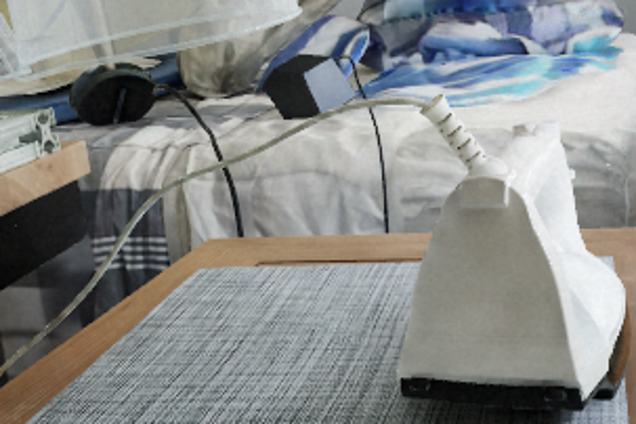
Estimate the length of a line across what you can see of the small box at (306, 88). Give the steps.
Physical span ~ 10.3 cm
Opposite edges: (277, 108), (339, 67)
Apparent span = sqrt((339 - 277)**2 + (108 - 67)**2) = 74 px
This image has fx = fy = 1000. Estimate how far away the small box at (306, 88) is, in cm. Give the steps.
Distance from the camera = focal length * physical span / apparent span = 1000 * 10.3 / 74 = 139.2 cm
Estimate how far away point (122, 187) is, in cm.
120.5
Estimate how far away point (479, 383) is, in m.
0.484
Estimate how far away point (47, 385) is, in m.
0.621
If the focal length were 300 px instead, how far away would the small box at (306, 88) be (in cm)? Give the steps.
Distance from the camera = focal length * physical span / apparent span = 300 * 10.3 / 74 = 41.8 cm
